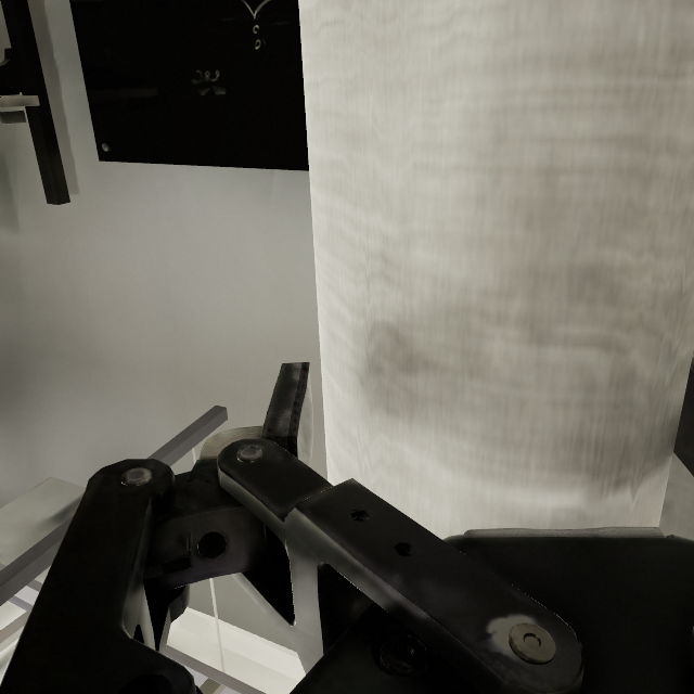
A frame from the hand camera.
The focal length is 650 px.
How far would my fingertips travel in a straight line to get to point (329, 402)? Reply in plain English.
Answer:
roughly 1.8 inches
